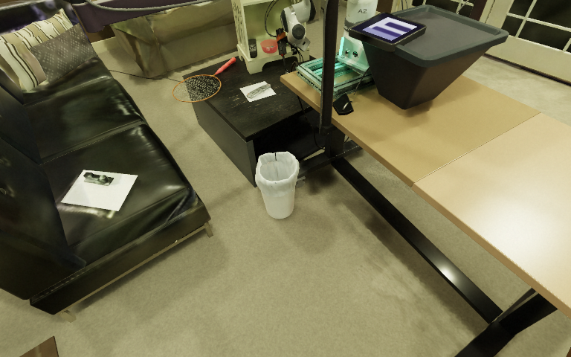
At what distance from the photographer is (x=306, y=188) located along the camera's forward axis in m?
1.778

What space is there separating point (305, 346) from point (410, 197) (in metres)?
0.968

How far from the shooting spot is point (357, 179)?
1.668m

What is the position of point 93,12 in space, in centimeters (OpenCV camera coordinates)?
(-33.2, -28.7, 52.2)

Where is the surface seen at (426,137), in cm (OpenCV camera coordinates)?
(45.4, -13.0, 97.2)

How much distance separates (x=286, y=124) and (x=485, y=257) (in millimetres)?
1403

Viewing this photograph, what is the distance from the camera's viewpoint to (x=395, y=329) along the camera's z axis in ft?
4.096

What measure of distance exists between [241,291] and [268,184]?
507 millimetres

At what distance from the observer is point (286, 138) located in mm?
2044

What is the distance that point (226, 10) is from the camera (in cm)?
273.1

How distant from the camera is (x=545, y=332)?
47.98 inches

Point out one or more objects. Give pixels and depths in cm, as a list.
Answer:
- badminton racket (230, 62): 199.2 cm
- lined waste bin (271, 183): 136.3 cm
- white paper (265, 94): 175.7 cm

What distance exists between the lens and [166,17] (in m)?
2.629

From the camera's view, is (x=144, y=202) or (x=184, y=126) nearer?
(x=144, y=202)

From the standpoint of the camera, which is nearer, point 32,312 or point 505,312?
point 505,312

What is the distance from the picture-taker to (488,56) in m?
2.696

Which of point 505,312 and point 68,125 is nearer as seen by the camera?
point 505,312

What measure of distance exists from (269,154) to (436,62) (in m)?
0.850
